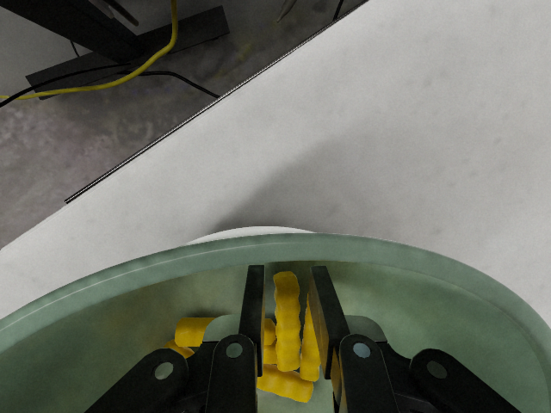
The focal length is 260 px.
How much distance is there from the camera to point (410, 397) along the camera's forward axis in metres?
0.069

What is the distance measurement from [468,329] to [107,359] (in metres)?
0.132

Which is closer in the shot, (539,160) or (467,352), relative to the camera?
(467,352)

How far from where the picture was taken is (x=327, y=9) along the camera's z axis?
0.881 metres

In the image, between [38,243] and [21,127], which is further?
[21,127]

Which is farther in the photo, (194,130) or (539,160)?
(539,160)

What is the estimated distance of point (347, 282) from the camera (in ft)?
0.421

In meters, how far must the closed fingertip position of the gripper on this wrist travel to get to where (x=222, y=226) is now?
0.041

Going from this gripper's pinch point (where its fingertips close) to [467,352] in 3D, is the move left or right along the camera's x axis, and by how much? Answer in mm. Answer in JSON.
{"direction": "right", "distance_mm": 59}

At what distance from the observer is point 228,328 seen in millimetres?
88

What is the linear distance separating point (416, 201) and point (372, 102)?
58mm

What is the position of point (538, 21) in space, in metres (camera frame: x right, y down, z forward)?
(0.121, -0.085, 0.121)

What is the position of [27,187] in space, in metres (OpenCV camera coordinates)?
(-0.864, -0.068, 0.919)

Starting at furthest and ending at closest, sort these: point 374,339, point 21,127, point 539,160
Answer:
1. point 21,127
2. point 539,160
3. point 374,339

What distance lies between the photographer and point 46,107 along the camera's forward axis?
0.856 m

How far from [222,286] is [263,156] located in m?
0.069

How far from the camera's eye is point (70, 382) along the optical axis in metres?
0.089

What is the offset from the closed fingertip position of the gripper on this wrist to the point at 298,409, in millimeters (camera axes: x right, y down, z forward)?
(7, 78, 25)

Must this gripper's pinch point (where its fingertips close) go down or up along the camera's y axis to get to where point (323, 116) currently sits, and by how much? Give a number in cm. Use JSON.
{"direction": "up", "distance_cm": 7.6}

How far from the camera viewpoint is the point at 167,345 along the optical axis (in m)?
0.127

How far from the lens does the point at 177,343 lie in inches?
4.90

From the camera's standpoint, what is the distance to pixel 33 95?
552 mm

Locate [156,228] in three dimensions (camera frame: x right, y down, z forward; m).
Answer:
(-0.057, 0.011, 0.126)

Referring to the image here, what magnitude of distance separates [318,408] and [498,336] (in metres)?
0.111

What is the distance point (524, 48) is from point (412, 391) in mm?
158

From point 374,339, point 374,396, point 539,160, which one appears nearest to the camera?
point 374,396

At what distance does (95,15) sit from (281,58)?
0.574 metres
